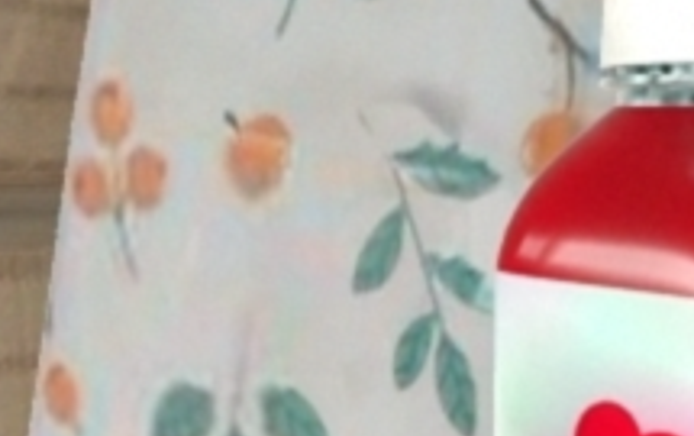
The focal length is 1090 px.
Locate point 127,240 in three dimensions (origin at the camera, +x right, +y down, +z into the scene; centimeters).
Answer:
(-7.2, 0.8, 35.8)

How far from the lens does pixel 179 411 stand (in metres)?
0.343

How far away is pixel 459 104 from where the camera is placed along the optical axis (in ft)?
0.868

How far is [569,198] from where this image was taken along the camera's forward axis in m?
0.178

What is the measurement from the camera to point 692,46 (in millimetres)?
171

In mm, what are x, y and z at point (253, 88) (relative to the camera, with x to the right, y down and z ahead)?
(-27, -37, 315)

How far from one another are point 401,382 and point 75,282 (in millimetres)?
149

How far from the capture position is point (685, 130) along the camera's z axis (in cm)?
17.1

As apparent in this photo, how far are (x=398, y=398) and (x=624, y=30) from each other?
0.131 meters

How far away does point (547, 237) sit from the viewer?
17.9cm

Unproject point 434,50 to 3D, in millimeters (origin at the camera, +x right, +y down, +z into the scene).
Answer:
(22, -41, 270)

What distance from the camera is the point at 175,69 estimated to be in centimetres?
33.9

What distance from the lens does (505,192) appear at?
25.6cm

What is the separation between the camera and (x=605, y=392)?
17.2 cm
